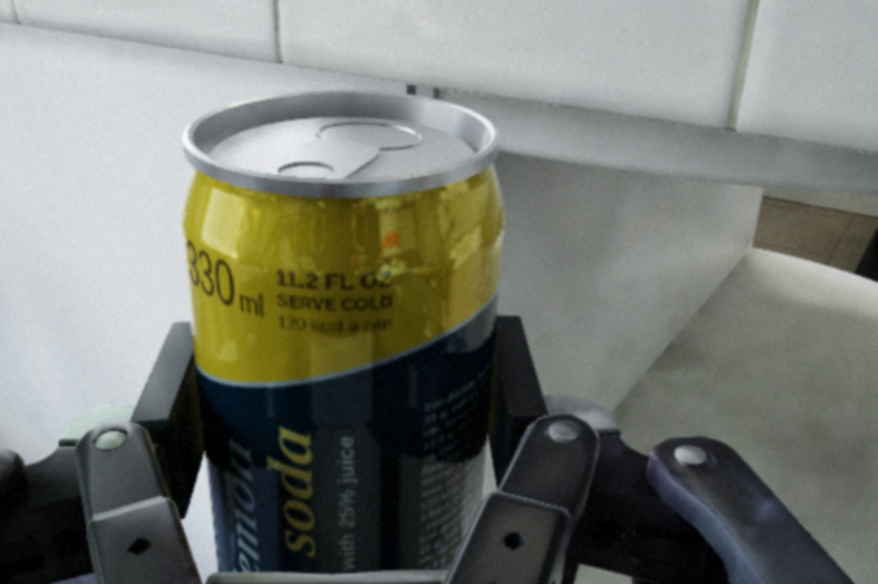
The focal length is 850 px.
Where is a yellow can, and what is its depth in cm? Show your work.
Pixel: (377, 370)
Edges: (191, 332), (496, 332)
Size in pixels = 496 - 191 = 305 px
Actual size ≈ 5.3 cm
Distance from the camera = focal length · actual size / size in pixels = 850 · 5.3 / 305 = 14.8 cm
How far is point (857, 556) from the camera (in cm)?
44.1
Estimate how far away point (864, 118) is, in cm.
20.1
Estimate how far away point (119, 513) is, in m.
0.113
